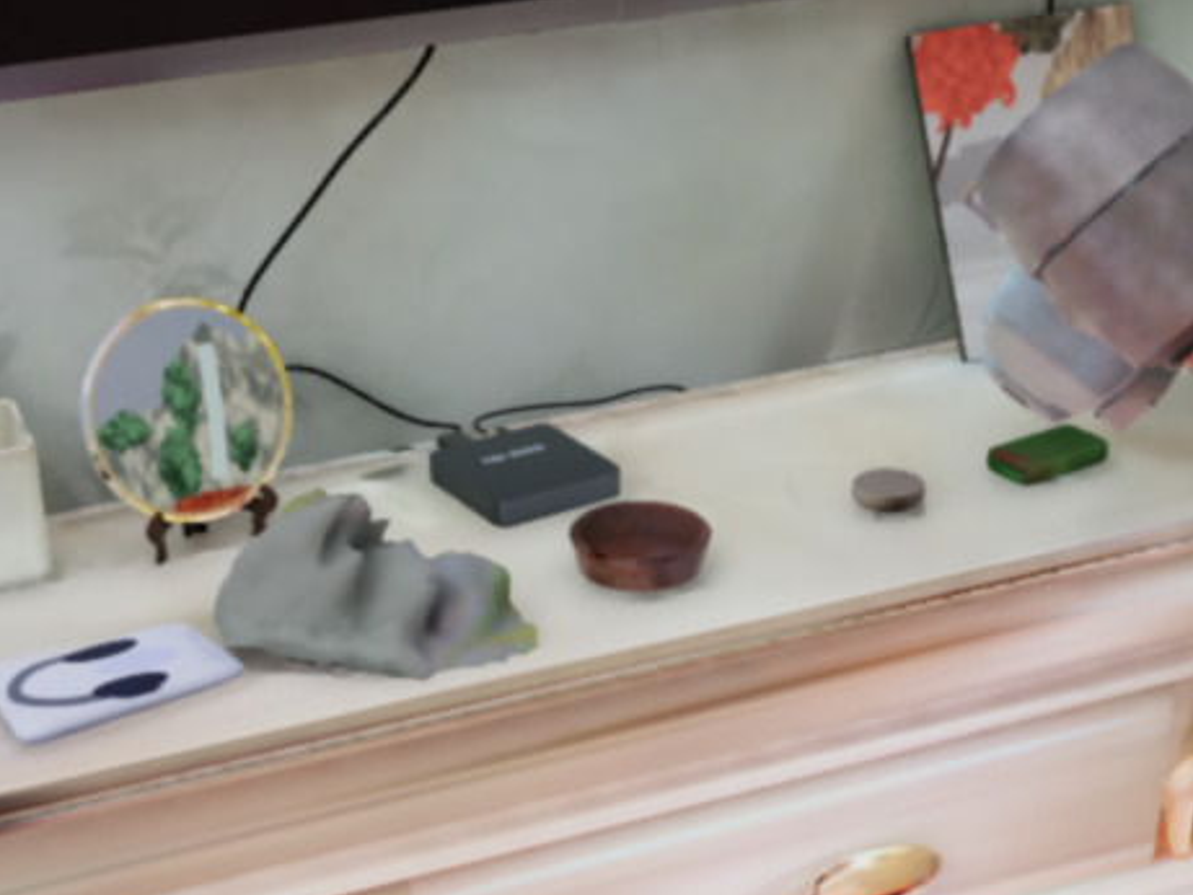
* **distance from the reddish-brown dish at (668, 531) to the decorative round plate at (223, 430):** 1.0 feet
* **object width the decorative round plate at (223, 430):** 0.5 feet
